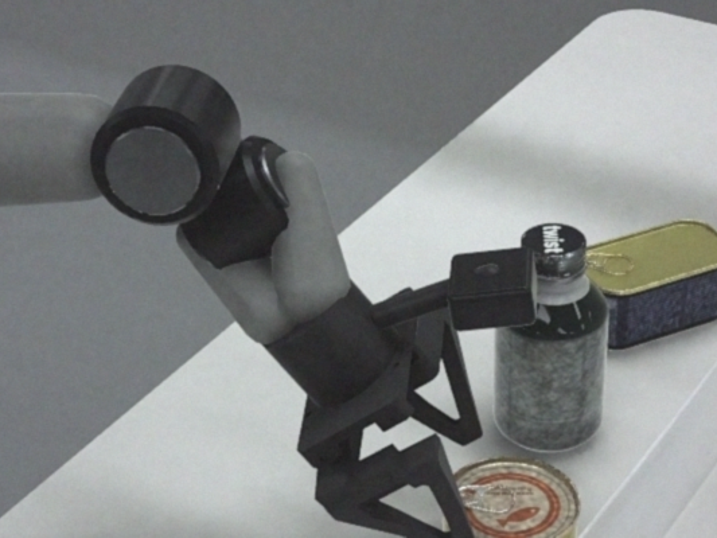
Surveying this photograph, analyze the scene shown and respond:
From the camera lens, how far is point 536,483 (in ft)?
3.341

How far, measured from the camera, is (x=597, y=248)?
3.874ft

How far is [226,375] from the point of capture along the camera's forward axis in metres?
1.158

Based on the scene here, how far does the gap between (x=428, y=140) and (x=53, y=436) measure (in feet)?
2.976

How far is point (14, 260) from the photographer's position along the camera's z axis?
273.8 cm

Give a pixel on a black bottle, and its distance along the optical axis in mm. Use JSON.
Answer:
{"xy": [552, 375], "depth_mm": 1046}

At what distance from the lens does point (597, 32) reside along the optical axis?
1.545 meters

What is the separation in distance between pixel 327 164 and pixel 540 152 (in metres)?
1.579

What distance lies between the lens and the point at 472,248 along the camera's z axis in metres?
1.273

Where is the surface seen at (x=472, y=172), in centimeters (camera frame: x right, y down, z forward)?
(8.4, -7.1, 135.9)

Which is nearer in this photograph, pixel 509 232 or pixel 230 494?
pixel 230 494

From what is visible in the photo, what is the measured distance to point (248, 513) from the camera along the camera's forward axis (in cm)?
104.8

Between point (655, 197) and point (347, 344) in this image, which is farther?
point (655, 197)

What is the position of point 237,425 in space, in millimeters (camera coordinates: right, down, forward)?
(-73, 95, 1116)

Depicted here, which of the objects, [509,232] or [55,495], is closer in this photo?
[55,495]

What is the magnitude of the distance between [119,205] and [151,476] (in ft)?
0.781

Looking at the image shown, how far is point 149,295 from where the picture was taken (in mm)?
2650

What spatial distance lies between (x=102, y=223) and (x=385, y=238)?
1.584 m
